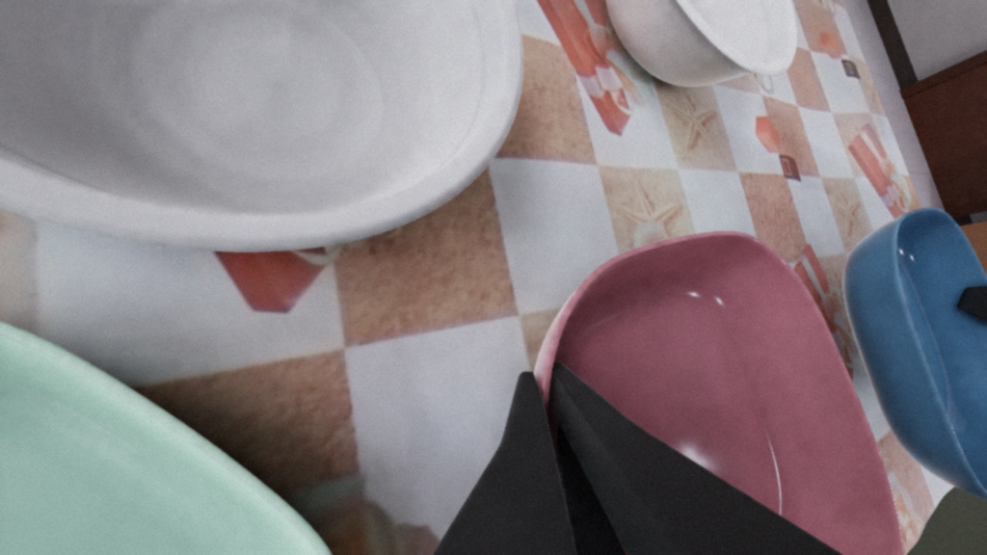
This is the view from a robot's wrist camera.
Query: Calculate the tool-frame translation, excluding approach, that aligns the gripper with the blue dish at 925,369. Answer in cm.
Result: Right by 17.5 centimetres, down by 3.4 centimetres.
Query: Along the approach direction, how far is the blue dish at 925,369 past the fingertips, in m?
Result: Around 0.048 metres.
